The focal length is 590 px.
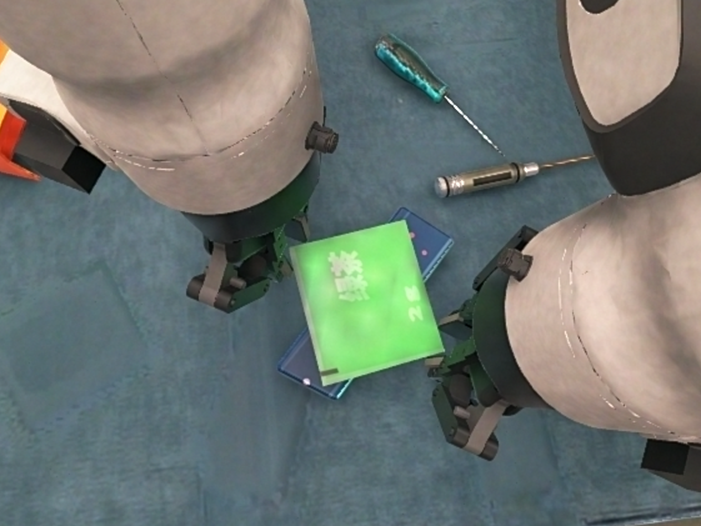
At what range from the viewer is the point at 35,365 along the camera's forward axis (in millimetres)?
450

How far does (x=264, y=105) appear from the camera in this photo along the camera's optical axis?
0.598 ft

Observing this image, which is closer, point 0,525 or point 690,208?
point 690,208

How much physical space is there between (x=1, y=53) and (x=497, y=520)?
1.735 ft

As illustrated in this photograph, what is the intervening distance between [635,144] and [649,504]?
0.421 meters

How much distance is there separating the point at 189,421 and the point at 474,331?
268mm

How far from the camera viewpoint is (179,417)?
451mm

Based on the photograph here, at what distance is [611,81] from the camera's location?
0.513ft

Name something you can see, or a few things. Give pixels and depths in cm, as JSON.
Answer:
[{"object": "bronze-grey screwdriver", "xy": [444, 183], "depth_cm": 50.5}, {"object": "green packet", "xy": [357, 270], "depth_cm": 40.9}]

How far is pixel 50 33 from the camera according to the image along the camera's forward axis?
0.130m

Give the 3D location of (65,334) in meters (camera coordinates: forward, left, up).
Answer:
(0.458, 0.224, -0.056)

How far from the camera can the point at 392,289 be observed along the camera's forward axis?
40.9 centimetres

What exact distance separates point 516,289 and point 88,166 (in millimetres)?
190

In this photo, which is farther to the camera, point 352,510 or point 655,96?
point 352,510

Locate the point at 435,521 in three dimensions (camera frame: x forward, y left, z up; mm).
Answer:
(451, -65, -198)

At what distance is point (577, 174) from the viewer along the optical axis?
0.539 m

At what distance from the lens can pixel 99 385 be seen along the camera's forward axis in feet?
1.480

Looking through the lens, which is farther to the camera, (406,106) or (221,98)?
(406,106)
